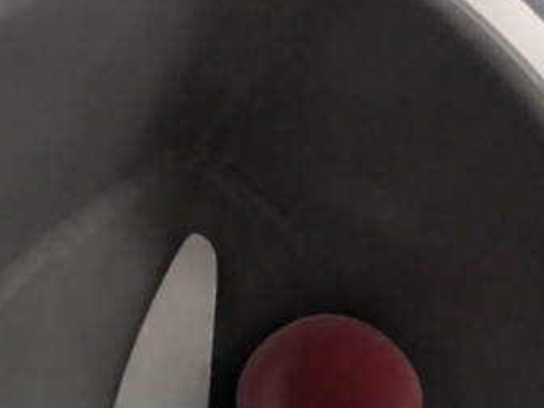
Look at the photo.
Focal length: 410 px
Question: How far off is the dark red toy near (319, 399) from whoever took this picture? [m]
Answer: 0.060 metres

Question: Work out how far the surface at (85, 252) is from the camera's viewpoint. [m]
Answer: 0.097 metres

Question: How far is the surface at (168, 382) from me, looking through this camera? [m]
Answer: 0.084 metres

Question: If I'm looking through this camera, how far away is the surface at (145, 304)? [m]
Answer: 0.095 metres

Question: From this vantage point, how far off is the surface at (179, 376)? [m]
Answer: 0.085 metres

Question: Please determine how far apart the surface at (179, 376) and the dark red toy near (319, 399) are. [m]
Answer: 0.039 metres

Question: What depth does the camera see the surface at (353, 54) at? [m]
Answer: 0.073 metres

